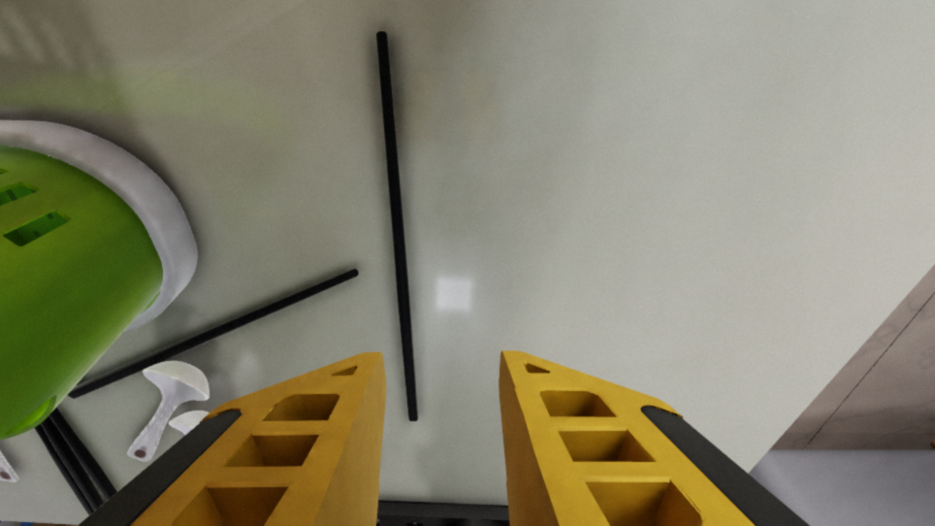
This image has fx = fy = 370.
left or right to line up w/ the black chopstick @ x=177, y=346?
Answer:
Left.
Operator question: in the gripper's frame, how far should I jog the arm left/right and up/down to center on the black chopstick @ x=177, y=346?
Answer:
Left: 0.165 m, then down: 0.095 m.
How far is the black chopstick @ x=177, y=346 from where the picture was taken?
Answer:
Approximately 0.233 m.
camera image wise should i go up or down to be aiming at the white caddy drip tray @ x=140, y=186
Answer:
Up.
